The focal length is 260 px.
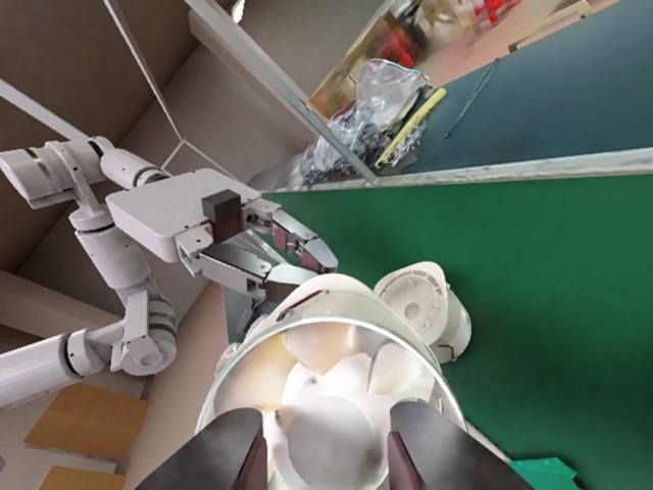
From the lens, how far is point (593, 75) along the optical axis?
0.491 meters

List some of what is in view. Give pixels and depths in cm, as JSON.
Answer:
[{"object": "yellow strip", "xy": [430, 101], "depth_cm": 91.3}]

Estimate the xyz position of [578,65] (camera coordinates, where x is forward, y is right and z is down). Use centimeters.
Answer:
(53.2, 51.1, -36.4)

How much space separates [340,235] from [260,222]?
1.898 ft

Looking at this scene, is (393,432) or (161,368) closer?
(393,432)

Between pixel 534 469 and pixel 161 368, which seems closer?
pixel 534 469

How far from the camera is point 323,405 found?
0.392 feet

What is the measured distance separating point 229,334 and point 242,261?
1063 mm

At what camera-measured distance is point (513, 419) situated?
31.4 centimetres

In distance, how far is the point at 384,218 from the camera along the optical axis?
2.529ft

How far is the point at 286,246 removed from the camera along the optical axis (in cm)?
33.8

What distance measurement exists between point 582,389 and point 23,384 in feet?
2.581

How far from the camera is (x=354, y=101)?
1151mm

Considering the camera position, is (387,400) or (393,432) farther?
(387,400)

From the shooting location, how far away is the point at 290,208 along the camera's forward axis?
1656 millimetres

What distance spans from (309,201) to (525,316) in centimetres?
117.6

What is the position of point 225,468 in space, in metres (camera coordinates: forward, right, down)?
(0.082, -0.031, 0.070)

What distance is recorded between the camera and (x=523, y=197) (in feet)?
1.528
